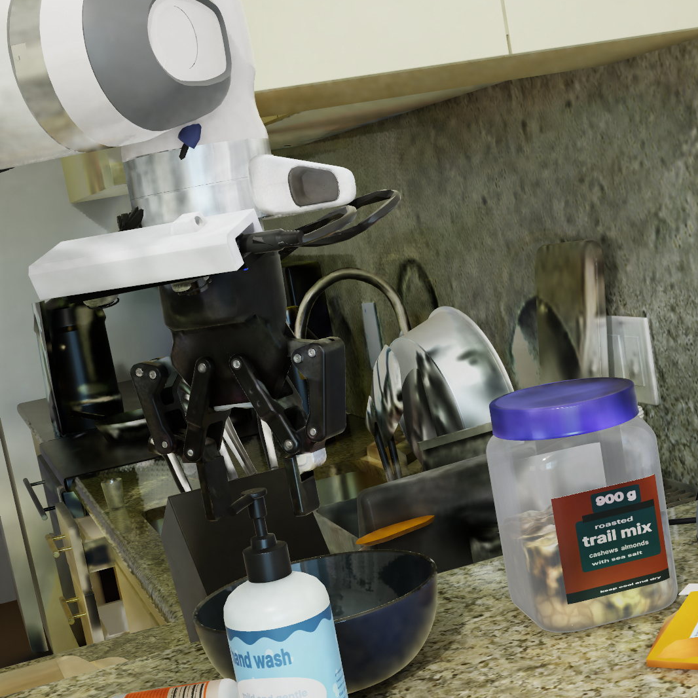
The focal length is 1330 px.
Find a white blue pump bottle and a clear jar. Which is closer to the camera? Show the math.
White blue pump bottle: pixel (300, 667), depth ≈ 80.3 cm
Clear jar: pixel (605, 570), depth ≈ 99.7 cm
Comparison: 80.3 < 99.7
Answer: white blue pump bottle
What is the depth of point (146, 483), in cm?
250.0
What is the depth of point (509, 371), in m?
2.026
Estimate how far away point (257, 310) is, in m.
0.775
